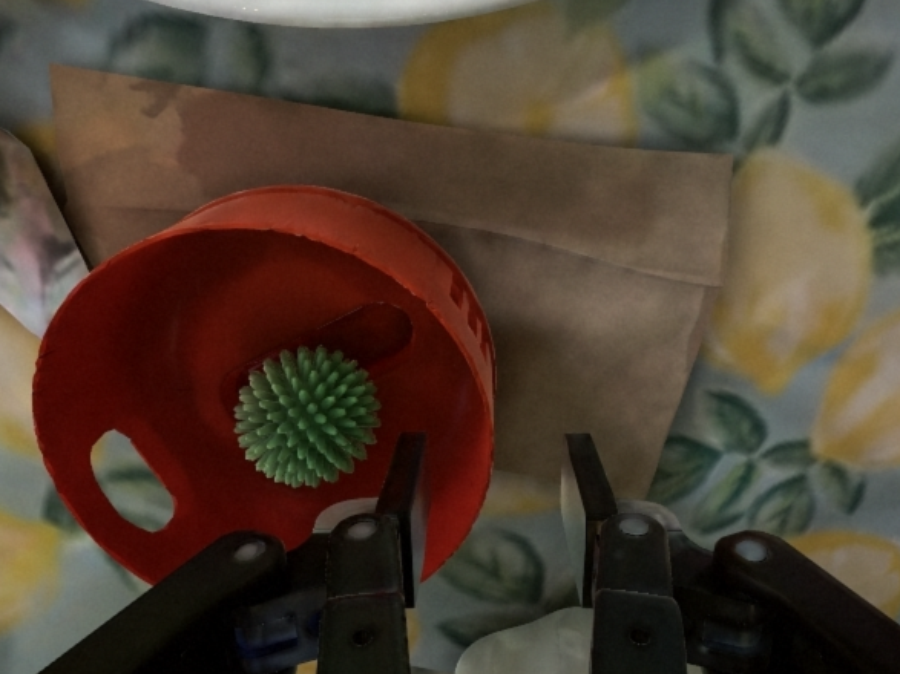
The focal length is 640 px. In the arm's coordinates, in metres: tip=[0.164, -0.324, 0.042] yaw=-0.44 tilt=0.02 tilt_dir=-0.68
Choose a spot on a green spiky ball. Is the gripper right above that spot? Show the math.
Green spiky ball: pixel (321, 392)
Where the gripper would land: (493, 442)
Offset right in the image ≈ -0.049 m
Offset up in the image ≈ 0.007 m
Image right, in the arm's axes = (cos(yaw), sin(yaw)) = (cos(-0.44), sin(-0.44)) = (0.905, -0.426)
Image up, in the arm's axes = (-sin(yaw), cos(yaw)) = (0.426, 0.905)
Move = offset right × image right + offset up × image up = -0.049 × (0.905, -0.426) + 0.007 × (0.426, 0.905) = (-0.041, 0.027) m
Goal = tip + move = (0.164, -0.324) + (-0.041, 0.027) = (0.123, -0.297) m
Length of the move = √((-0.041)² + 0.027²) = 0.049 m
Lined up (within 0.02 m)? 0.049 ≥ 0.02, so no
